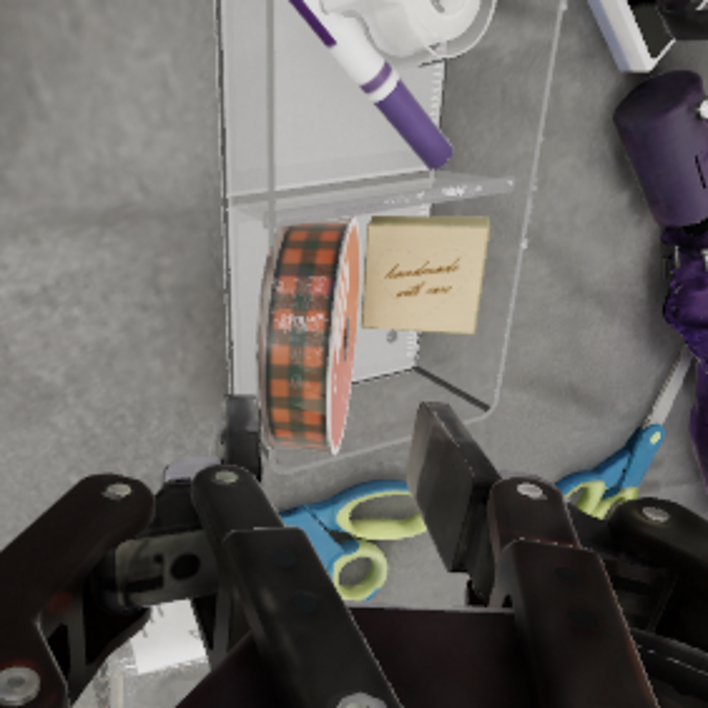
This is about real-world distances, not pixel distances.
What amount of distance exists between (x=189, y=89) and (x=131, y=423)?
14.8cm

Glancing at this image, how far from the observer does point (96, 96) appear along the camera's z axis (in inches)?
10.79

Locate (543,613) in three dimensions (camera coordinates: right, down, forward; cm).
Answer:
(2.2, 3.3, 9.3)

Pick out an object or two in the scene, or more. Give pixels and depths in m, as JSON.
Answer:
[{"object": "tan square block", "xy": [448, 274], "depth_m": 0.349}, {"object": "clear tape dispenser", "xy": [387, 3], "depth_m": 0.295}, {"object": "plaid ribbon spool", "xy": [289, 355], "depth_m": 0.262}]

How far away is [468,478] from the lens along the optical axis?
14.0cm

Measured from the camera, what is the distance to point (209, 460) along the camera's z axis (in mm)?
136

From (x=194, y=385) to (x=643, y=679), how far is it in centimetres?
27.9

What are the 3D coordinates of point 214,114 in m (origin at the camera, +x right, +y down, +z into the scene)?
(-0.062, -0.098, 0.304)

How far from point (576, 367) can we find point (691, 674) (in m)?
0.411

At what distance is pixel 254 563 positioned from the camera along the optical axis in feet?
0.300

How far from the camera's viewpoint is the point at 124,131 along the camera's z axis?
0.284 metres

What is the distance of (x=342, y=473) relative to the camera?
0.415 meters

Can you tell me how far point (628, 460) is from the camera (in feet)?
1.817

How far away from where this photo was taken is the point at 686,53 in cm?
45.1

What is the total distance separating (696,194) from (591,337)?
9.5 centimetres
